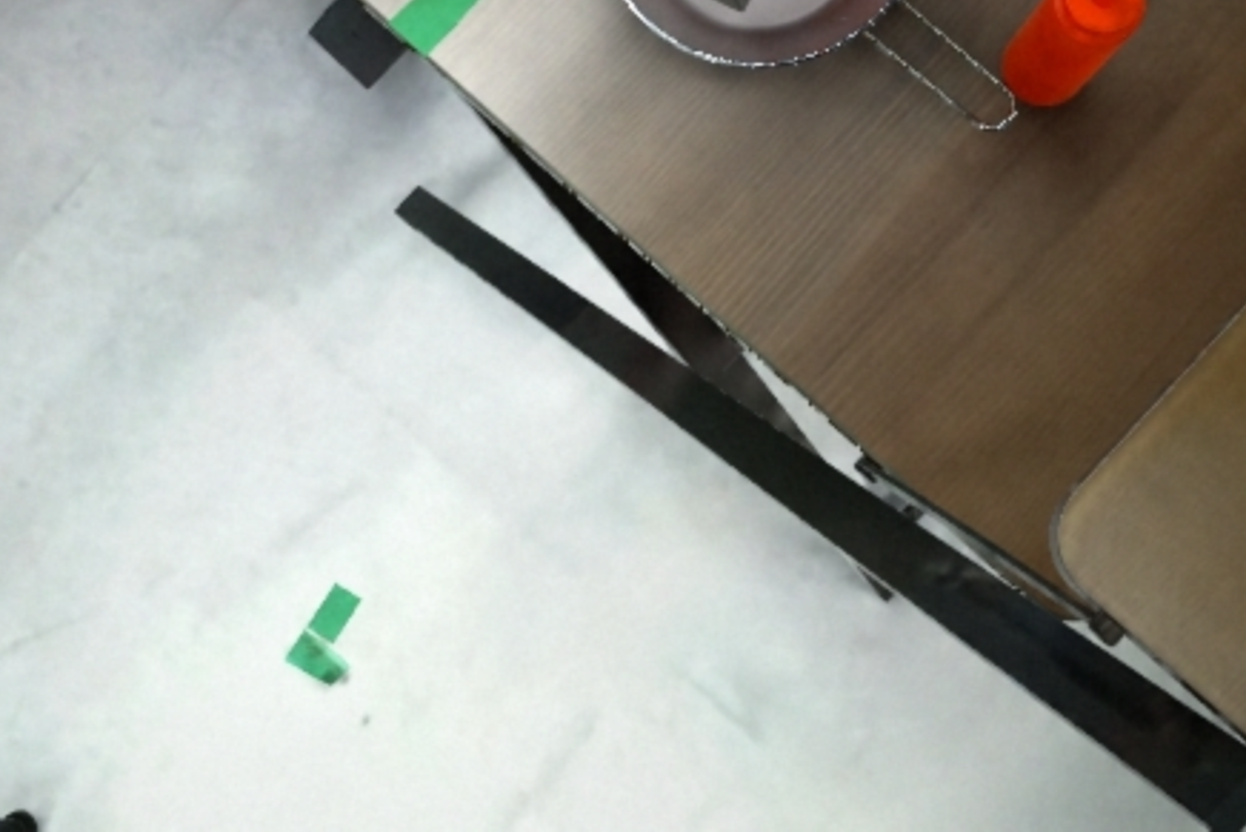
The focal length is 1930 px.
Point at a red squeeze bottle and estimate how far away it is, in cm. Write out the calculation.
Location: (1070, 35)
Opposite edges: (1040, 0), (1102, 62)
Apparent span = sqrt((1102 - 1040)^2 + (62 - 0)^2) = 88 px
Physical span ≈ 3.4 cm
Distance from the camera = focal length * physical span / apparent span = 1930 * 3.4 / 88 = 74.6 cm
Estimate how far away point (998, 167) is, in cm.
81.7
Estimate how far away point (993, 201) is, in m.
0.81
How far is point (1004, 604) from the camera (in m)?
0.79
